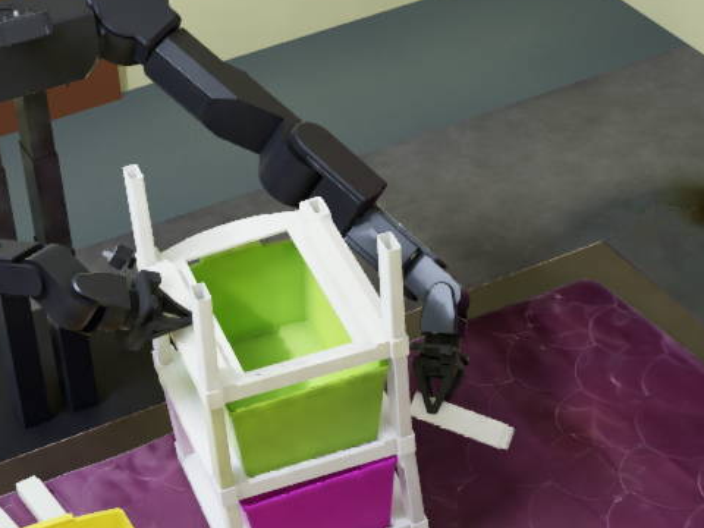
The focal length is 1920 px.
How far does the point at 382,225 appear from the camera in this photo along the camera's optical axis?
299.1 centimetres

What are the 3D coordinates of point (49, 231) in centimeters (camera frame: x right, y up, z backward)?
(-52.2, 5.7, -330.0)

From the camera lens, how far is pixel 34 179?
3.242 m

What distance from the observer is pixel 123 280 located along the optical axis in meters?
2.573

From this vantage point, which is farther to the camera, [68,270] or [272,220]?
[272,220]

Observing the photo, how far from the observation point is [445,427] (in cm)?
293.5

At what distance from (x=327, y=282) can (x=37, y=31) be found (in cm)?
59.7

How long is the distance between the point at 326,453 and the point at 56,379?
1055 millimetres

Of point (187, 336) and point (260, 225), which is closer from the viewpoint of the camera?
point (187, 336)

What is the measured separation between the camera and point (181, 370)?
9.351 ft

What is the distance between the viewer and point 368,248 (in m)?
2.992

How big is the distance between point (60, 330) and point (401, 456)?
3.034 feet

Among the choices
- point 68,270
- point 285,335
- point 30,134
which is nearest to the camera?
point 68,270

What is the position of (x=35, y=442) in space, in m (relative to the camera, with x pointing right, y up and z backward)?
(-0.572, -0.323, -3.468)

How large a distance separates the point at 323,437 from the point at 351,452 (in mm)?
46

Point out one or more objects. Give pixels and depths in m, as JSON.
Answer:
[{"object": "white plastic leg", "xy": [484, 429], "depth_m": 2.914}]

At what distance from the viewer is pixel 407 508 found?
9.178 ft

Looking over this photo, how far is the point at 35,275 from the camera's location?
8.290 feet
